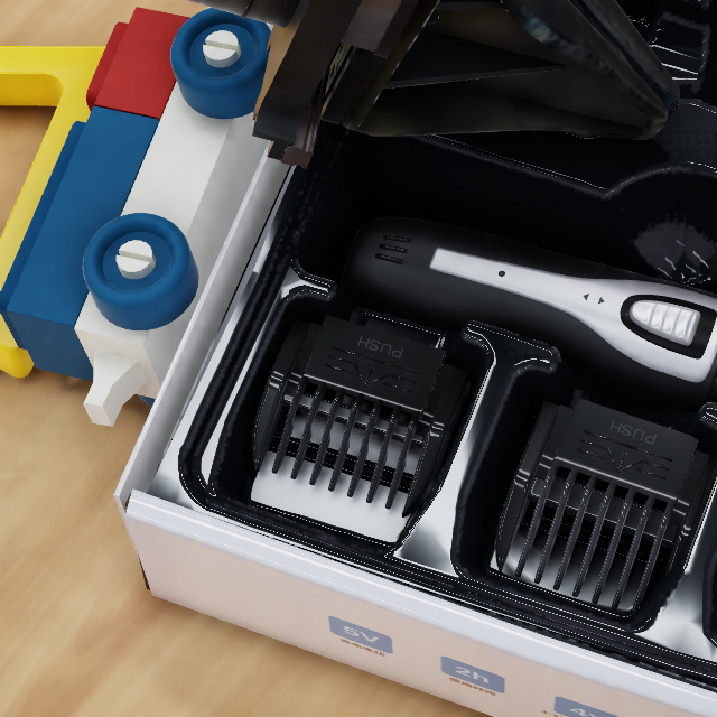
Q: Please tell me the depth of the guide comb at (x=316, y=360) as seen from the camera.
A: About 69.5 centimeters
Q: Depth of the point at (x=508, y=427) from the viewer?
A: About 68.6 centimeters
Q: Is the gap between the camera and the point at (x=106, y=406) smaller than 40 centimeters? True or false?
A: False
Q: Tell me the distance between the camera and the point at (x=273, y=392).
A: About 68.9 centimeters
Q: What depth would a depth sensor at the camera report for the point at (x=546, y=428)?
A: About 68.6 centimeters
